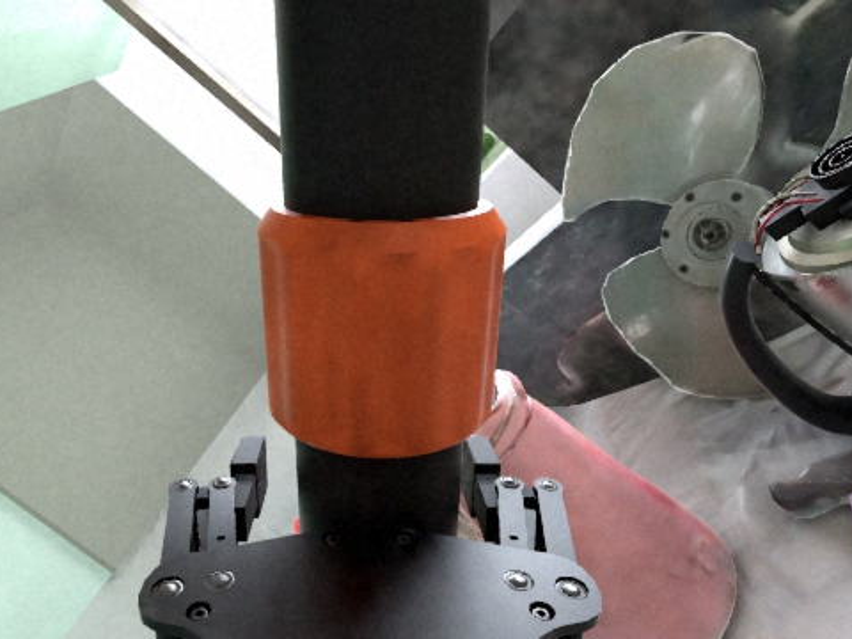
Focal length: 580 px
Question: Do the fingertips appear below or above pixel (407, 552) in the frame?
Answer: In the frame, the fingertips are above pixel (407, 552).

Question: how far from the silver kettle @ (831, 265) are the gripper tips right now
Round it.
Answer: 0.36 m from the fingertips.

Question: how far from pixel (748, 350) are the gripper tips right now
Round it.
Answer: 0.41 m from the fingertips.

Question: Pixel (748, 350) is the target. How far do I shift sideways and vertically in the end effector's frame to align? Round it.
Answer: Go 0.30 m right and 0.06 m down.

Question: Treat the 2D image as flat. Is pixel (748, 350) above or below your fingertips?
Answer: Pixel (748, 350) appears above the fingertips in the 2D image.

